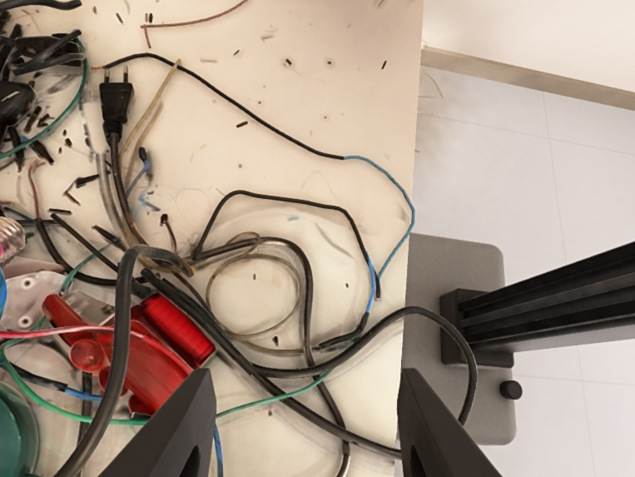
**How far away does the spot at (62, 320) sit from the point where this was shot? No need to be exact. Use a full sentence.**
In camera coordinates, the spot at (62, 320) has a depth of 26 cm.

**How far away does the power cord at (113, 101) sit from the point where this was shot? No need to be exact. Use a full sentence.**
In camera coordinates, the power cord at (113, 101) has a depth of 33 cm.

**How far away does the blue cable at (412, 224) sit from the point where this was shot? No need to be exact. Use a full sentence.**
In camera coordinates, the blue cable at (412, 224) has a depth of 36 cm.

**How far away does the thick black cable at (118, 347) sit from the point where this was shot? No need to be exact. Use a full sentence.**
In camera coordinates, the thick black cable at (118, 347) has a depth of 18 cm.

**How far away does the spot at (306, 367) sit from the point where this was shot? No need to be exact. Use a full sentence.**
In camera coordinates, the spot at (306, 367) has a depth of 30 cm.

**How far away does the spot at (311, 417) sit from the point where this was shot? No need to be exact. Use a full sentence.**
In camera coordinates, the spot at (311, 417) has a depth of 29 cm.

